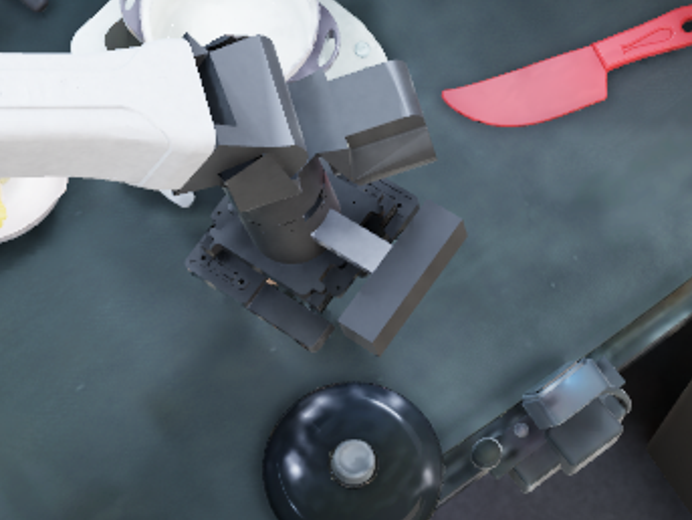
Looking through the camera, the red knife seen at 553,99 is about 1.3 m away.
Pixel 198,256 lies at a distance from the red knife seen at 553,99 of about 0.3 m.
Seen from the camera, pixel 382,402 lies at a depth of 1.2 m.
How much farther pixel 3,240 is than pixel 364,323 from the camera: 0.2 m.
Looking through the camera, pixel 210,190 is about 1.3 m away.
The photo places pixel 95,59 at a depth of 0.9 m.
